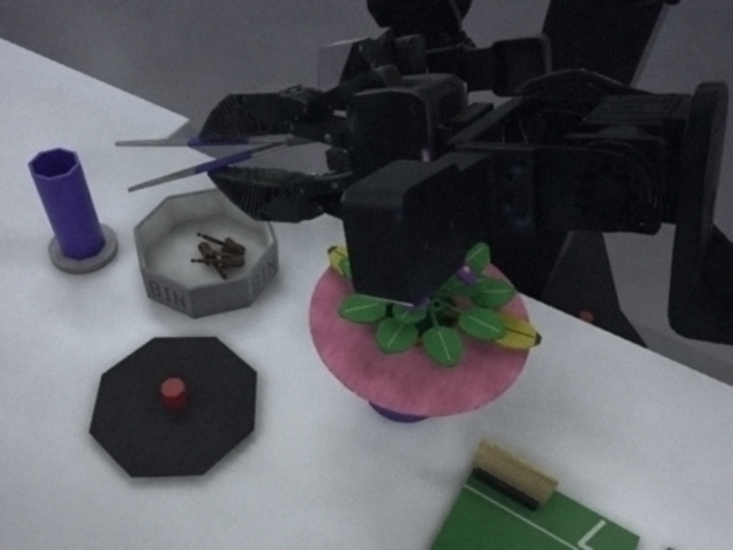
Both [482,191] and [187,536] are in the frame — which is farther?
[187,536]

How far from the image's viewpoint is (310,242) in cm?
81.9

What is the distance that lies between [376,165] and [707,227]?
16.0 cm

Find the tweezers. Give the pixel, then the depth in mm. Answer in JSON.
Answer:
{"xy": [244, 155], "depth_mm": 445}

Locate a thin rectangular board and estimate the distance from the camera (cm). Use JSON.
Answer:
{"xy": [543, 488], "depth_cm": 59.3}

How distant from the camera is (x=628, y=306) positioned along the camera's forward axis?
71.16 inches

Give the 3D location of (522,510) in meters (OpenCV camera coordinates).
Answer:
(0.139, 0.209, 0.610)

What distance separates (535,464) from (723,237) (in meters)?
0.362

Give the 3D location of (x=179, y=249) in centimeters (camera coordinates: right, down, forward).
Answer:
(-21.6, -3.0, 79.1)

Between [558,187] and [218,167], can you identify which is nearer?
[558,187]

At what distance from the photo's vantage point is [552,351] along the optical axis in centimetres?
73.7

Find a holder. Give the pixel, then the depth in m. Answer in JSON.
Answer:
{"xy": [70, 254], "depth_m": 0.759}

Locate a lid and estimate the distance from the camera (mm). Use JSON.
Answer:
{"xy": [160, 393], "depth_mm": 660}

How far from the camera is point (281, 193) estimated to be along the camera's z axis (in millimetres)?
417

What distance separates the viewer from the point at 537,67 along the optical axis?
0.589 meters

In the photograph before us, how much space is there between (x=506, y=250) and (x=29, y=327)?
888mm

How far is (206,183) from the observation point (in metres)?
0.874

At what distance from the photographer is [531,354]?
0.733 metres

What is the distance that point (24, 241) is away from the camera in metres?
0.790

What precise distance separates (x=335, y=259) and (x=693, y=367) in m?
1.381

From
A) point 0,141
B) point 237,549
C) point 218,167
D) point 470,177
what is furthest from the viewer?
point 0,141
